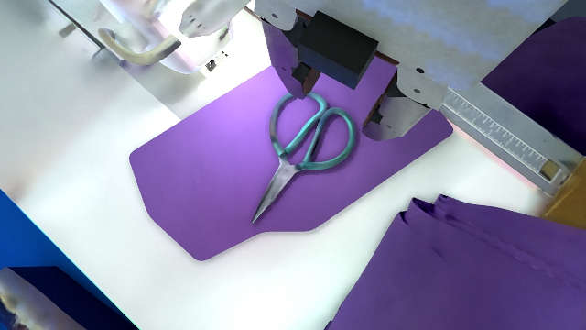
<question>Compute the depth of the point at (83, 323) in camera coordinates.</question>
<answer>The camera is 58 cm from the point at (83, 323).</answer>
<question>how far away is the green handled scissors near (284, 171) from the camera in this shot</question>
<answer>Approximately 48 cm.</answer>
<question>How do the point at (274, 209) and the point at (16, 283) compare, which is closer to the camera?</question>
<answer>The point at (274, 209) is closest.</answer>
<question>Could you tell me how far apart the green handled scissors near (284, 171) and the point at (151, 62) really are?</question>
<answer>It's about 21 cm.</answer>
<question>For this photo, is the point at (151, 62) or the point at (497, 68) closer to the camera?</question>
<answer>Pretty sure it's the point at (151, 62).</answer>
<question>Find the depth of the point at (220, 9).</question>
<answer>It's about 32 cm away.</answer>
